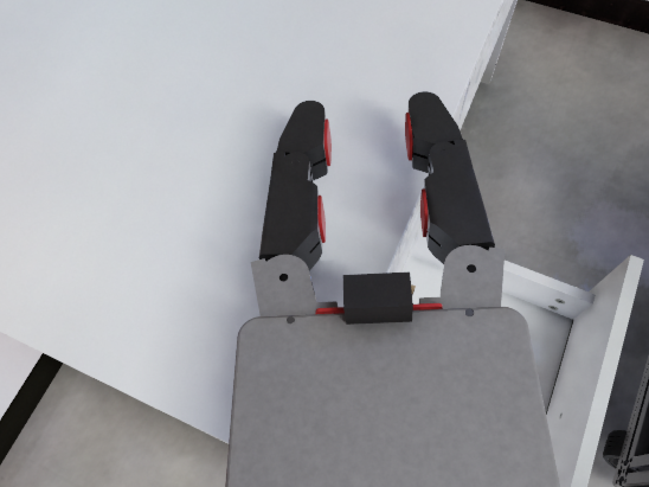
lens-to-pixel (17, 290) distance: 50 cm
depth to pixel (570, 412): 74 cm
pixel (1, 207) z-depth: 53 cm
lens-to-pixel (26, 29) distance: 61 cm
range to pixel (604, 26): 153 cm
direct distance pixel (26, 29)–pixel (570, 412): 75 cm
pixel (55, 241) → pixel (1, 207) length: 6 cm
